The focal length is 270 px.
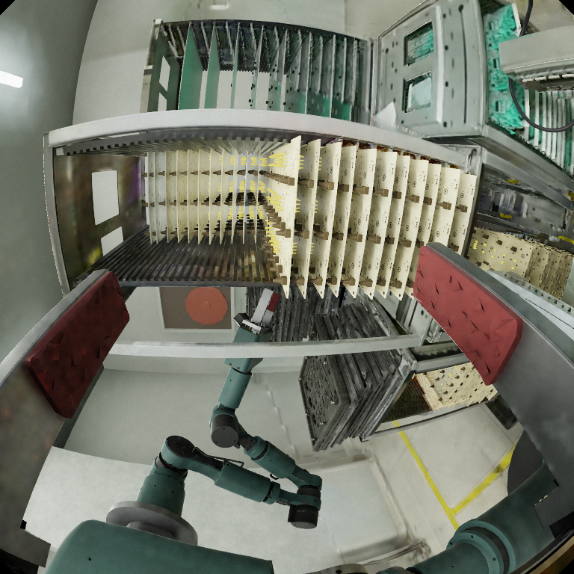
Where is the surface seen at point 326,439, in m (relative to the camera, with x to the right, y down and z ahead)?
(0.089, 0.347, 0.547)

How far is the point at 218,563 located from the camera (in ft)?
0.69

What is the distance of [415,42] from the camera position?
1.340 feet

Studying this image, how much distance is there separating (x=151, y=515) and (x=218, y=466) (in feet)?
0.74

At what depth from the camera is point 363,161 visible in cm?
26.8

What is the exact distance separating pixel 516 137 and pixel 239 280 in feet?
1.63

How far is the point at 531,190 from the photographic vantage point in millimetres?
570

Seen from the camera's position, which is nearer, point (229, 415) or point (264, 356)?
point (264, 356)

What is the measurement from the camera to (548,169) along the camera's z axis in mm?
305

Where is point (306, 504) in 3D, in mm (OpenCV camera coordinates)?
(43, 492, 480)

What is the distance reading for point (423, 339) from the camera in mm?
415

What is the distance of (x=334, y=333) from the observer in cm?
58.4

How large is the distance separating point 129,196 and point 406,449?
1.94m

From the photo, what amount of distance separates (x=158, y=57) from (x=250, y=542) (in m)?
2.31

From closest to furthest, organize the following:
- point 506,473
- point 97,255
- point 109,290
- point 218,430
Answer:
point 109,290, point 97,255, point 218,430, point 506,473

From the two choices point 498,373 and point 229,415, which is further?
point 229,415

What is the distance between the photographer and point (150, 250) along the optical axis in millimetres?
404
